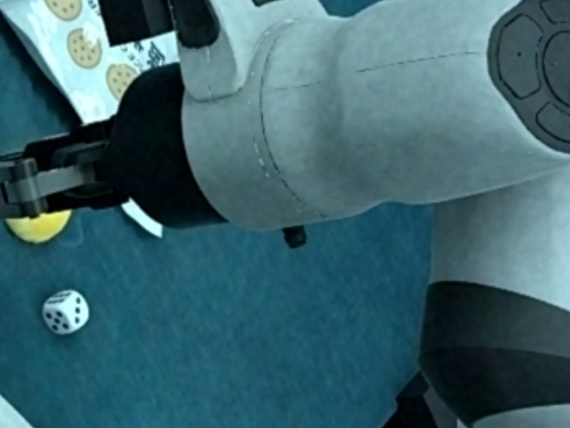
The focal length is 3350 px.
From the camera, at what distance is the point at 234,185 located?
4.732 ft

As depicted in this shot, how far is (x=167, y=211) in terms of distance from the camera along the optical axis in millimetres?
1486

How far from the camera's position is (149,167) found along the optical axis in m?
1.474

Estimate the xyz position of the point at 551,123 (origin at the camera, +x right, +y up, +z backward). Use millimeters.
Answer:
(107, 37, -1361)

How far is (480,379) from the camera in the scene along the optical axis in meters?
1.424

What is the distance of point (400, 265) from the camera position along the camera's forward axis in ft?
6.688

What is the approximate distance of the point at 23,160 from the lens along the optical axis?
4.885ft

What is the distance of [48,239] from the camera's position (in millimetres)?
1789

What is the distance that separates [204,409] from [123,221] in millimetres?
119

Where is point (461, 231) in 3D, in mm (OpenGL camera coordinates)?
(75, -7, -1444)

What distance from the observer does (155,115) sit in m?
1.470

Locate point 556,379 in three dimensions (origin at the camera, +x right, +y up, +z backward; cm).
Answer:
(11.4, -7.0, -141.5)

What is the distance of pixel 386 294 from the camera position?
202.4 centimetres
